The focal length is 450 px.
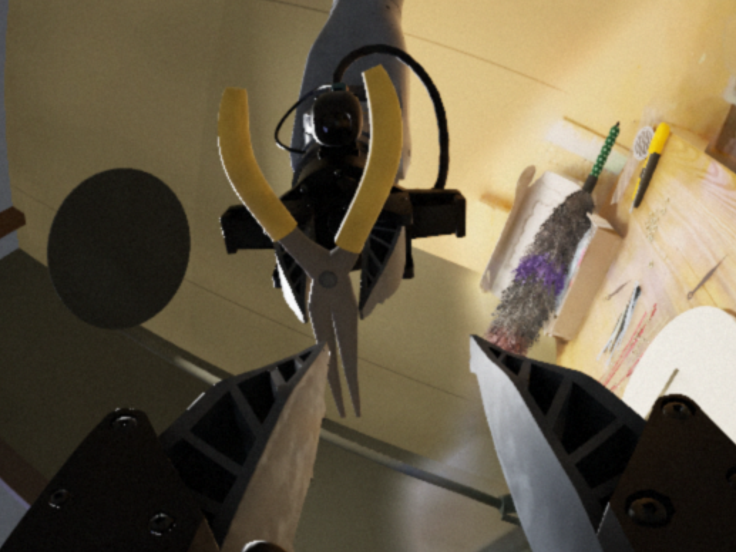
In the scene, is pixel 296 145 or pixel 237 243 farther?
pixel 296 145

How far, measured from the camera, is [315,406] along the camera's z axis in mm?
99

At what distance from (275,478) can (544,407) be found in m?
0.056

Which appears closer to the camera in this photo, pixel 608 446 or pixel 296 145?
pixel 608 446

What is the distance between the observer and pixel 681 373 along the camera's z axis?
1.139 ft

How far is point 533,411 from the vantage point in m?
0.069

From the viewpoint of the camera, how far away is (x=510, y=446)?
8.0 centimetres

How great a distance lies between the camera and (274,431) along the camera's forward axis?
70mm

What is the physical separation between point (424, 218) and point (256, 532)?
0.213m

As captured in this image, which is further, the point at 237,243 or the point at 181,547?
the point at 237,243

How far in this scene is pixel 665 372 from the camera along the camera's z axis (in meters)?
0.368

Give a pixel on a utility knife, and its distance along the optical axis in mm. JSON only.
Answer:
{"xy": [638, 198], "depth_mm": 591}

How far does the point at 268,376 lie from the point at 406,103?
1.143 feet

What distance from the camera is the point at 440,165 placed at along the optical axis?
293 mm

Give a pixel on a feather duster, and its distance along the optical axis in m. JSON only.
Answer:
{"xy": [541, 278], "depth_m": 0.731}

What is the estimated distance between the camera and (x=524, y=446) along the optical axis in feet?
0.235

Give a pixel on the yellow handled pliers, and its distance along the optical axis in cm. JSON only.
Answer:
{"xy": [328, 296], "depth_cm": 17.2}

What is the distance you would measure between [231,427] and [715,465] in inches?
3.17

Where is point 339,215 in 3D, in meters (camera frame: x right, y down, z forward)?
(-0.016, -0.033, 0.246)

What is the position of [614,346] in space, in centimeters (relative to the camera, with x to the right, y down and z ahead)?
(32.2, 9.5, 52.9)
